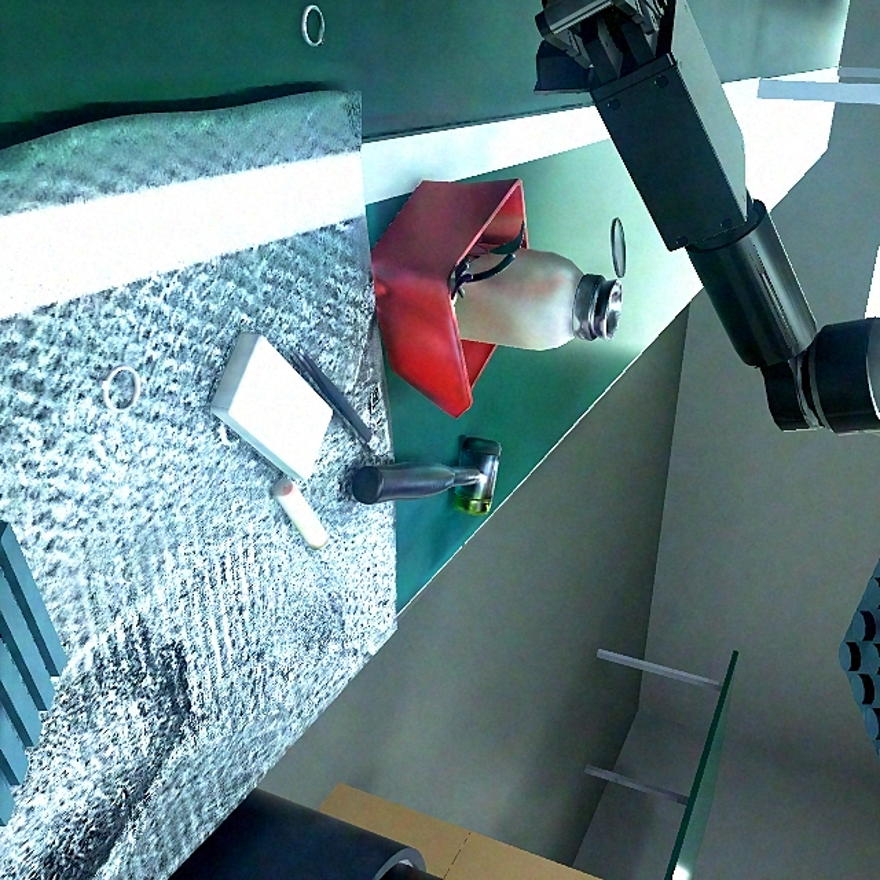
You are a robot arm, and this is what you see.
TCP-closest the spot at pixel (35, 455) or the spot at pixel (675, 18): the spot at pixel (35, 455)
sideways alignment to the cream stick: left by 8.2 cm
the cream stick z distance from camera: 51.8 cm
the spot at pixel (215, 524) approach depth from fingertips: 25.3 cm
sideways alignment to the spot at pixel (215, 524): left by 11.3 cm
